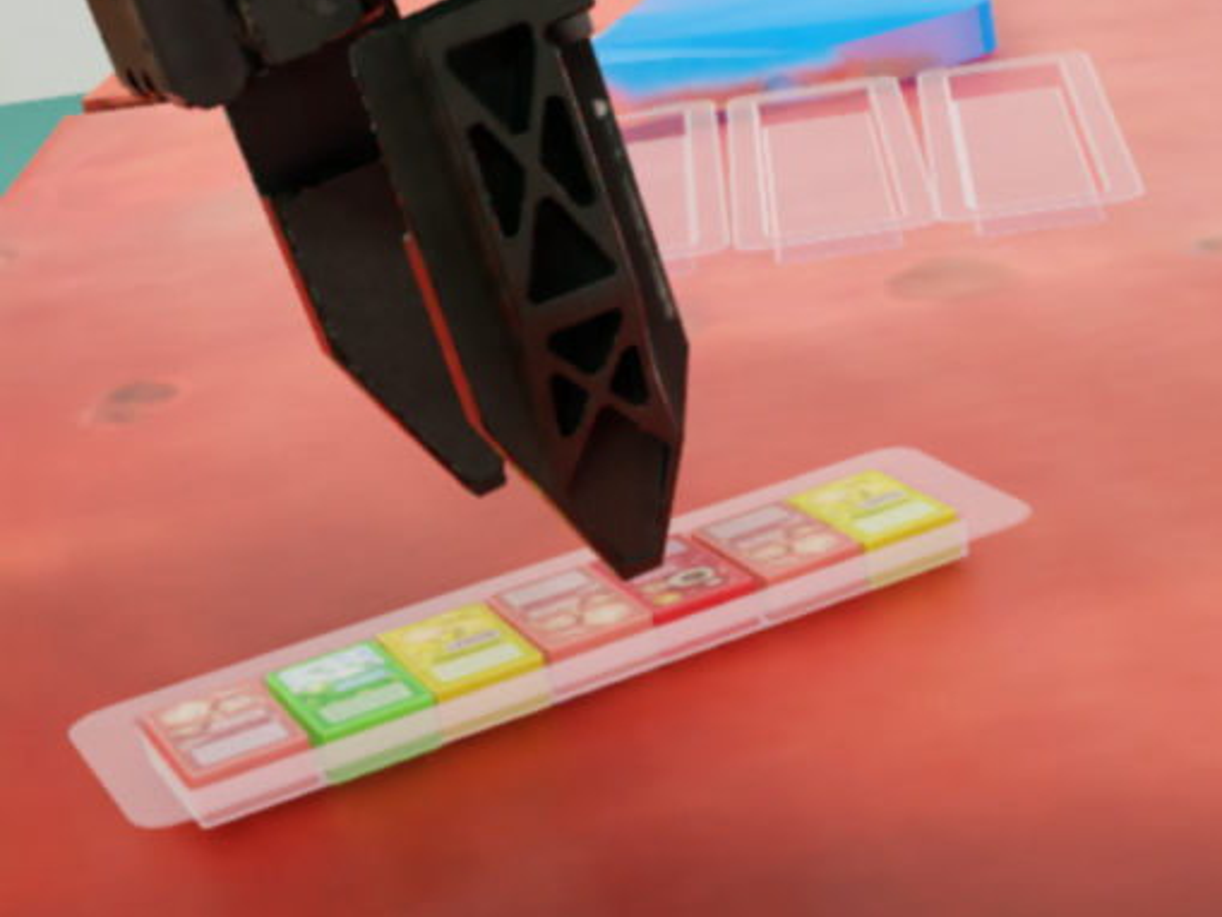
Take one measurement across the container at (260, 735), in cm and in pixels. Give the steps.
Real span ≈ 13.7 cm
Edge pixels: (103, 786), (993, 488)
Apparent span = √((993 − 103)² + (786 − 488)²) = 939 px
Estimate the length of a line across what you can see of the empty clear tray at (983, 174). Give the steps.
Real span ≈ 4.3 cm
Edge pixels: (927, 158), (1118, 131)
Apparent span = √((1118 − 927)² + (158 − 131)²) = 193 px
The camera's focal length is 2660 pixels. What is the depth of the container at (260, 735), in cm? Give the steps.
Depth = focal length × real span ÷ apparent span = 2660 × 13.7 ÷ 939 = 38.8 cm
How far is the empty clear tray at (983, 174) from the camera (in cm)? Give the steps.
Depth = focal length × real span ÷ apparent span = 2660 × 4.3 ÷ 193 = 59.3 cm
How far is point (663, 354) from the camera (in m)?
0.337
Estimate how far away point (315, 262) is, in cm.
38.2
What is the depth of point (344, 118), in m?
0.385
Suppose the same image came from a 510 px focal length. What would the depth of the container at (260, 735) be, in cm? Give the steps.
Depth = focal length × real span ÷ apparent span = 510 × 13.7 ÷ 939 = 7.4 cm
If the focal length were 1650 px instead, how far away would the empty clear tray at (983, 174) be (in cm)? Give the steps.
Depth = focal length × real span ÷ apparent span = 1650 × 4.3 ÷ 193 = 36.8 cm
